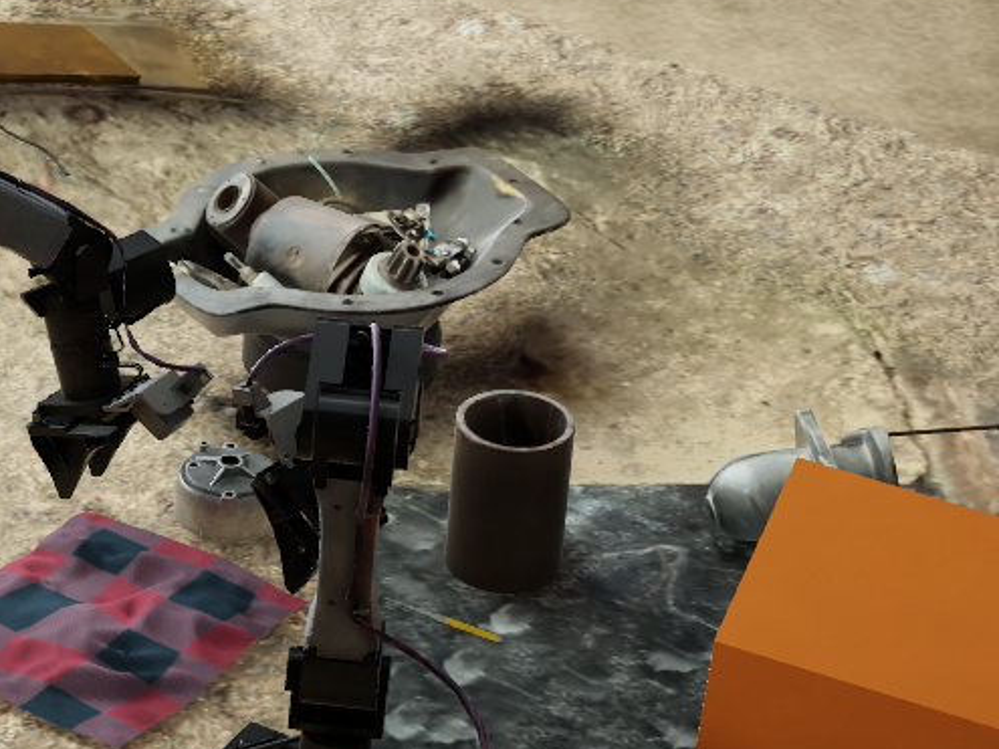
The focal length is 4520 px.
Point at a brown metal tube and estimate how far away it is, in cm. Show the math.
Location: (511, 487)
Edges: (498, 593), (518, 389)
Size in pixels = √((518 − 498)² + (593 − 389)²) = 205 px
Actual size ≈ 19.1 cm
Depth = focal length × actual size / size in pixels = 4520 × 19.1 / 205 = 421.1 cm
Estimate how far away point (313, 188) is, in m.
4.611
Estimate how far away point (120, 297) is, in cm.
420.9
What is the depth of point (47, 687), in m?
4.027
